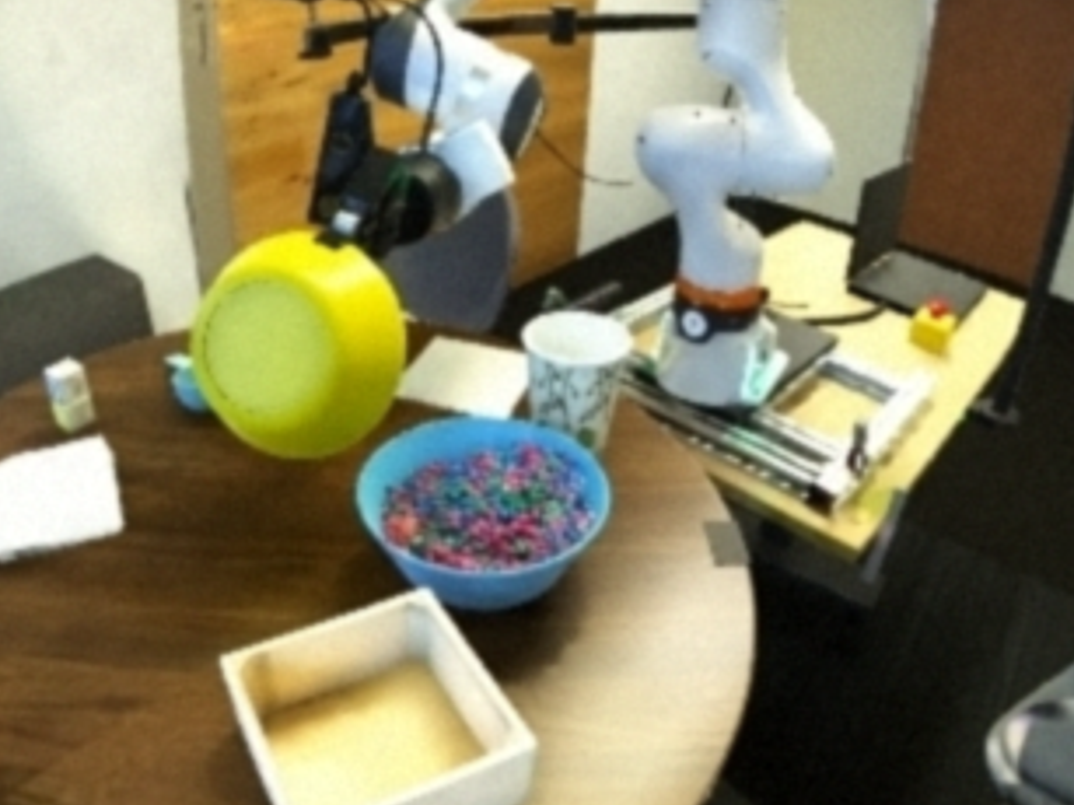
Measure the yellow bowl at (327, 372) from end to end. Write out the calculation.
Physical size ≈ 15.8 cm
Opposite edges: (224, 422), (377, 269)
Apparent size = √((377 - 224)² + (422 - 269)²) = 216 px
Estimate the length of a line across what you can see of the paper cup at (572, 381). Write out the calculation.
Physical size ≈ 7.2 cm
Opposite edges: (528, 369), (615, 393)
Apparent size = √((615 - 528)² + (393 - 369)²) = 90 px
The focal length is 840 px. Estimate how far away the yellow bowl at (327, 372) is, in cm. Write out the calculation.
Distance from the camera = focal length × physical size / apparent size = 840 × 15.8 / 216 = 61.4 cm
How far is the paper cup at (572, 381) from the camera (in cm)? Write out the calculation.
Distance from the camera = focal length × physical size / apparent size = 840 × 7.2 / 90 = 67.2 cm
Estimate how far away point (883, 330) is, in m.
1.432
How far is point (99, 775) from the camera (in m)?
0.435
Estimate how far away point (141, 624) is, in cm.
54.2
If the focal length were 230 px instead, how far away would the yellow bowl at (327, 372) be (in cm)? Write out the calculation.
Distance from the camera = focal length × physical size / apparent size = 230 × 15.8 / 216 = 16.8 cm
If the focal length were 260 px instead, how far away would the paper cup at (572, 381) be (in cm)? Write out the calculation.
Distance from the camera = focal length × physical size / apparent size = 260 × 7.2 / 90 = 20.8 cm
